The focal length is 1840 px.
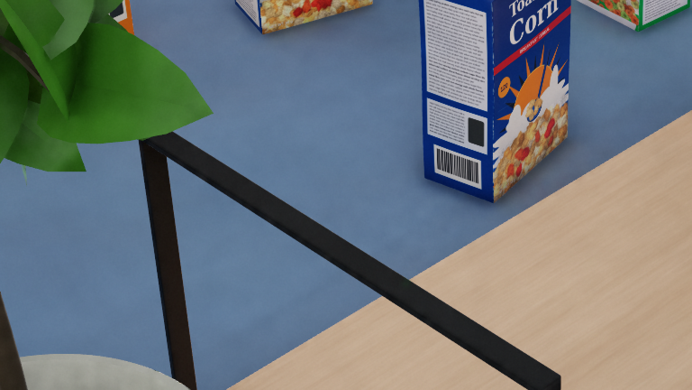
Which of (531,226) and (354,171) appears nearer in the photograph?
(531,226)

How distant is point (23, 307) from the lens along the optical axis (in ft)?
2.929

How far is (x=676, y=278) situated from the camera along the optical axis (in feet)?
2.662

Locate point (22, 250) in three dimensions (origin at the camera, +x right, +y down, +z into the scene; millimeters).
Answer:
(-164, 28, 931)

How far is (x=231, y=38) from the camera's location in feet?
3.594

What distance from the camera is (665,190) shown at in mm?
867

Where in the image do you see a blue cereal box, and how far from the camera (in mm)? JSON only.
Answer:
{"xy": [490, 67], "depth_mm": 896}

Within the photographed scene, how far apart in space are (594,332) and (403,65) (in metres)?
0.314

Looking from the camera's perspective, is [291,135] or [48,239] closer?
[48,239]

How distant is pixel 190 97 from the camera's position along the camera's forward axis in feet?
1.180

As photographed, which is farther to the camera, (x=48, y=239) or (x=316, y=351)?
(x=48, y=239)

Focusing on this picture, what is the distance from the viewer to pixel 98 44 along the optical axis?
1.223 feet

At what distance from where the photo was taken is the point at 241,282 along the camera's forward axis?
90.0cm

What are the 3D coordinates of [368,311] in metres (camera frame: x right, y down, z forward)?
(0.010, 0.051, 0.804)

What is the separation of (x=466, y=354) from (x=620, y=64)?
12.71 inches

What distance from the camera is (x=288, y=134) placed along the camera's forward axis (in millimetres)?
1006

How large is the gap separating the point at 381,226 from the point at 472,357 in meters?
0.169

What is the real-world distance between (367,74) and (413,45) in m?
0.041
